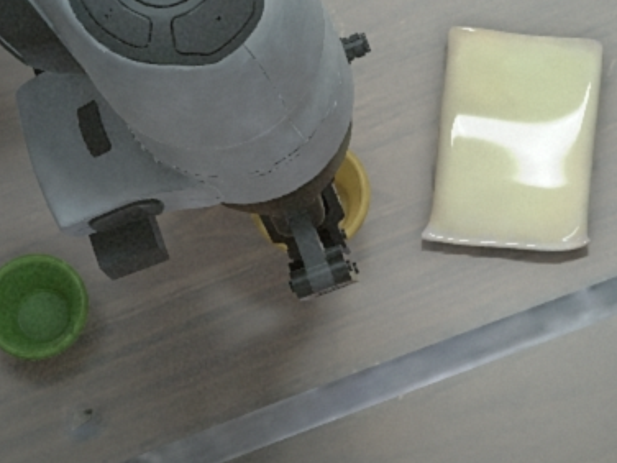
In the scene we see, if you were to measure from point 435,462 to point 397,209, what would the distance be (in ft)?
0.403

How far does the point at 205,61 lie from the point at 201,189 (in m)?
0.132

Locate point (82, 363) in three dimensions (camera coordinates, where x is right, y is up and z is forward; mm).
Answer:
(-107, -63, 1293)

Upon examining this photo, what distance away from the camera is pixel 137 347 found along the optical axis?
1292mm

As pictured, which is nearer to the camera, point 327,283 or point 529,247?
point 327,283

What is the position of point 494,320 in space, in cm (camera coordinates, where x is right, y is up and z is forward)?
(8.7, -4.2, 127.8)

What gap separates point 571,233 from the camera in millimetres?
1271

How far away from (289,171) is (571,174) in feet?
0.844

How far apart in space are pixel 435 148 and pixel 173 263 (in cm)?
13.7

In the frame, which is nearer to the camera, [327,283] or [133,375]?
[327,283]

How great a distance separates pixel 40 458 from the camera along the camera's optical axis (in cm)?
128.4

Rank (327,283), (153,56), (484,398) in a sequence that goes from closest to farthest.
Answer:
(153,56) → (327,283) → (484,398)

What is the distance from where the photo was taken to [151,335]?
4.242ft

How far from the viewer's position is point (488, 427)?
1266 mm

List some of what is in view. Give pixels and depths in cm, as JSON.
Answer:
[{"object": "green stacking cup", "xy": [20, 307], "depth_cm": 130.1}]

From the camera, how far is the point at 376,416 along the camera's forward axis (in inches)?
50.10

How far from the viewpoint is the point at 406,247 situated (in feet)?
4.235

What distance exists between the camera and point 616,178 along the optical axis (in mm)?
1289
